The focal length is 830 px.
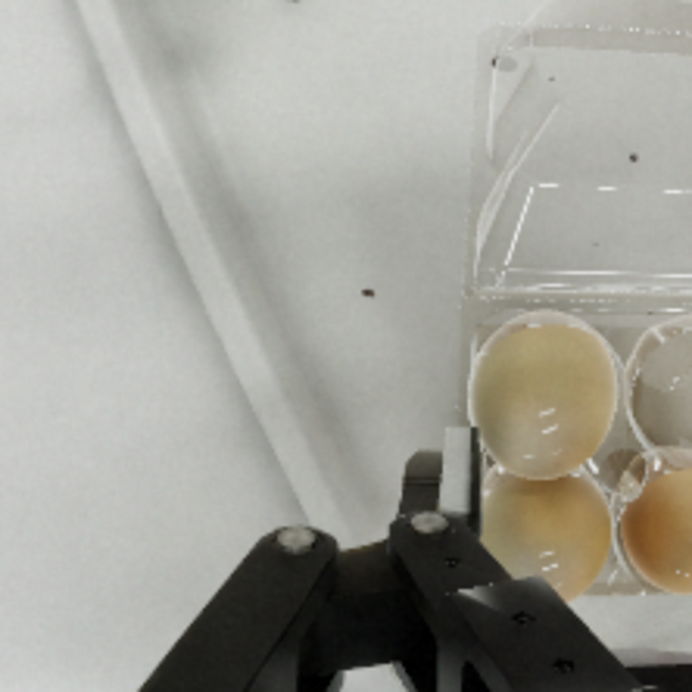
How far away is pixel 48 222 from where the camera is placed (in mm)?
294

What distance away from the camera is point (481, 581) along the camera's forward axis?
103 mm

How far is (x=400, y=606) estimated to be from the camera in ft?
0.372

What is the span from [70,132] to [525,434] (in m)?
0.191

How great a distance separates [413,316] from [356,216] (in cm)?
3.9

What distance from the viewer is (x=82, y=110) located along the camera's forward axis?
0.280 meters

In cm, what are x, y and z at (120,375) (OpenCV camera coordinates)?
(-8.7, 1.1, 31.0)

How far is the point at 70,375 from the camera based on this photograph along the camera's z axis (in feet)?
1.025

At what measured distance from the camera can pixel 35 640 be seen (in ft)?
1.177

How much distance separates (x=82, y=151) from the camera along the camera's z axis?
28.5 cm

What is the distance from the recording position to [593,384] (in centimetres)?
22.5

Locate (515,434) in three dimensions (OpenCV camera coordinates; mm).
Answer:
(46, 24, 221)

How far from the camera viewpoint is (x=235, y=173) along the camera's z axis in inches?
10.83

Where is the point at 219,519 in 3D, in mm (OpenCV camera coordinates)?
(-51, 69, 324)
